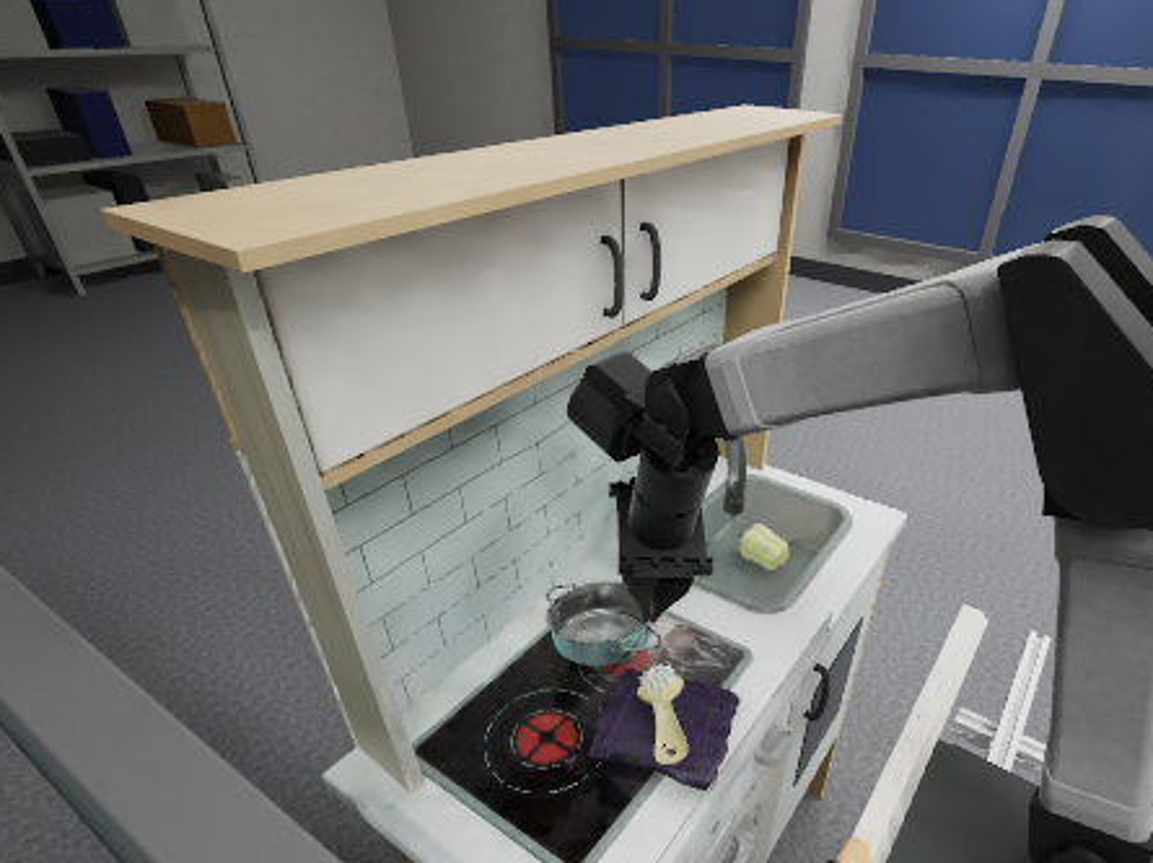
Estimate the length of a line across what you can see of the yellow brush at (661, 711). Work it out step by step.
Real size ≈ 8.9 cm
Edge pixels: (658, 666), (666, 766)
Apparent size = sqrt((666 - 658)^2 + (766 - 666)^2) = 100 px
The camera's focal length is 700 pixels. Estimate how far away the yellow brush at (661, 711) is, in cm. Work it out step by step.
Distance = focal length * real size / apparent size = 700 * 8.9 / 100 = 62.3 cm
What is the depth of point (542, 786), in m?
0.569
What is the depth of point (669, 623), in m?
0.723
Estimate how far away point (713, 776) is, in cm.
56.3
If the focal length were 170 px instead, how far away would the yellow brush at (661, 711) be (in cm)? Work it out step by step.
Distance = focal length * real size / apparent size = 170 * 8.9 / 100 = 15.1 cm
